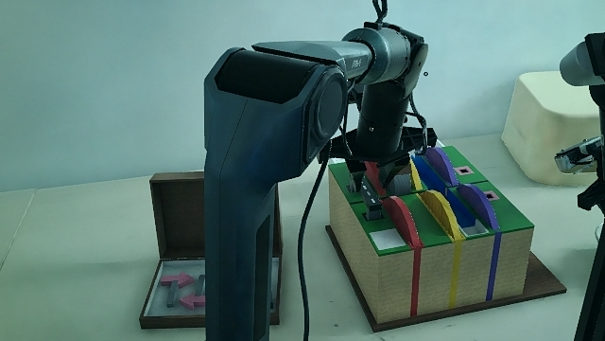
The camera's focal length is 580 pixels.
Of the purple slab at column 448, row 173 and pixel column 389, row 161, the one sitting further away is the purple slab at column 448, row 173.
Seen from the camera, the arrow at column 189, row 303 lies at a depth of 84.8 centimetres.
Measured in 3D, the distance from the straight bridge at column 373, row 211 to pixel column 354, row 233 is 5.8 centimetres.
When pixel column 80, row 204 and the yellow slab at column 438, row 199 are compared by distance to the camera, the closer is the yellow slab at column 438, row 199.
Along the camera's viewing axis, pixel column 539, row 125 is 109.6 centimetres out.
